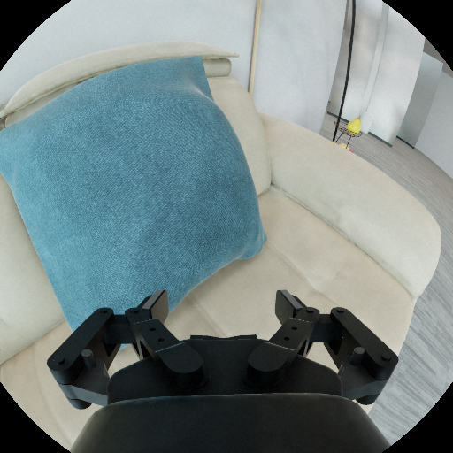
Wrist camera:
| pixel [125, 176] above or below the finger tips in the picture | Above. |
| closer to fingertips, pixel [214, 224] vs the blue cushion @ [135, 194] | Pixel [214, 224]. |
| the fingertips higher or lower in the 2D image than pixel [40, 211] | Lower. |
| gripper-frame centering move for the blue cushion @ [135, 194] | Left 87 mm, then up 91 mm. |
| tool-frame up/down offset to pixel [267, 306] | Down 89 mm. |
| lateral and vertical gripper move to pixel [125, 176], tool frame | Left 98 mm, then up 109 mm. |
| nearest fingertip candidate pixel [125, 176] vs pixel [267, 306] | Pixel [125, 176]. |
